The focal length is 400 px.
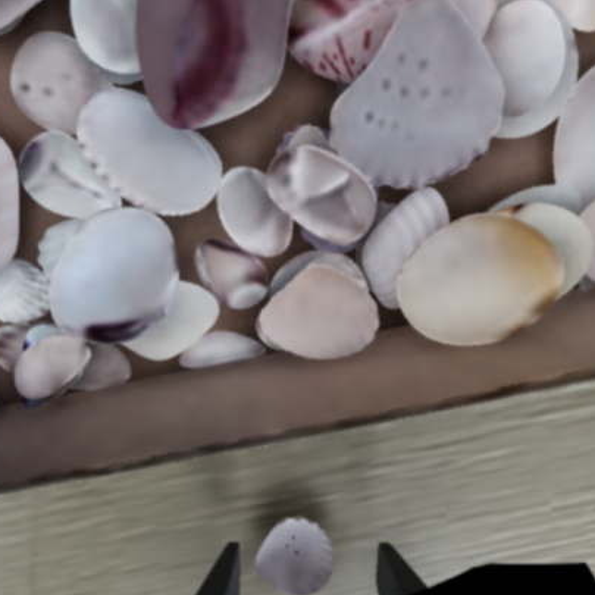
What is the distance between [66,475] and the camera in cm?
7.0

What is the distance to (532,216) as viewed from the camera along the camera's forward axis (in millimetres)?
90

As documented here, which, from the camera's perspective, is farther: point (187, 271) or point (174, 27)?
point (187, 271)

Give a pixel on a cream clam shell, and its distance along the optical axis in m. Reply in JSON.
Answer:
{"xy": [488, 291], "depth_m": 0.090}

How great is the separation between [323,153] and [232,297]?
4.1cm

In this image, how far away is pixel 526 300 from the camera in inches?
3.41

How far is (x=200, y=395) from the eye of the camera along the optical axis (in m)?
0.090

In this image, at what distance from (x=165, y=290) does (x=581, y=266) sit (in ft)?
0.305

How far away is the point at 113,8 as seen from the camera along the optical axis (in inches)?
3.18

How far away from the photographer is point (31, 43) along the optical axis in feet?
0.278

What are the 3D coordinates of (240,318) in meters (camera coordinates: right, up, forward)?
(-0.015, -0.006, 0.104)

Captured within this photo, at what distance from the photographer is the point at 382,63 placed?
0.078m

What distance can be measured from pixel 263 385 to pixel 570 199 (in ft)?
0.268

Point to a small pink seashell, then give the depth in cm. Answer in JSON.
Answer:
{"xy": [300, 553], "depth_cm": 12.5}

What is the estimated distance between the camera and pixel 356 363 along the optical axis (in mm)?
91

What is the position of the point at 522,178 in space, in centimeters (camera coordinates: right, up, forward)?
(5.4, 2.8, 9.9)

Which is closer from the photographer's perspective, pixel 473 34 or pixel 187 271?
pixel 473 34

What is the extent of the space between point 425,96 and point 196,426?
0.260ft

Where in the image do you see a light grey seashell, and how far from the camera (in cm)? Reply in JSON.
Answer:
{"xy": [459, 97], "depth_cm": 8.1}
